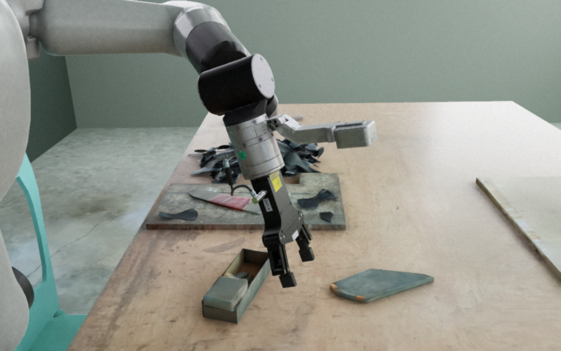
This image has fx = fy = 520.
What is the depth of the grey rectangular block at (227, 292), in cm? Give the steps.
Real size ≈ 5.4 cm
Edges: (209, 288), (242, 296)
Size in pixels = sqrt((242 - 209)^2 + (296 - 288)^2) = 34 px
Depth = focal length * real size / size in pixels = 520 * 5.4 / 34 = 82.6 cm
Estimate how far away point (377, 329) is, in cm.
78.1
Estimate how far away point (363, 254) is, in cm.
98.6
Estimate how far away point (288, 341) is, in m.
0.76
